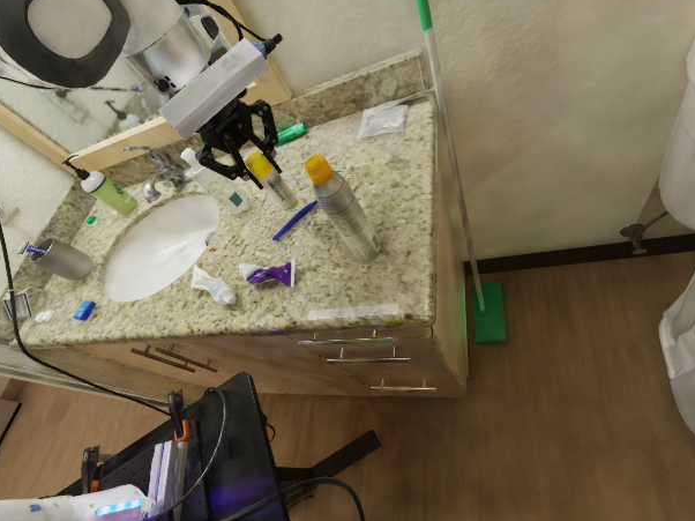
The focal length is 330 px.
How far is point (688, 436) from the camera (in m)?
0.932
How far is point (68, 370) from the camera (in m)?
1.039
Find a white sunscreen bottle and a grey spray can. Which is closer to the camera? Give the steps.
White sunscreen bottle: at (285, 199), depth ≈ 59.3 cm
Grey spray can: at (353, 225), depth ≈ 50.0 cm
Comparison: 50.0 < 59.3
Closer to the camera: grey spray can
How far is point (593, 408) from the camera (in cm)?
104.1
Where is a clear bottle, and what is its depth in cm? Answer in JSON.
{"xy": [230, 202], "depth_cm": 75.4}
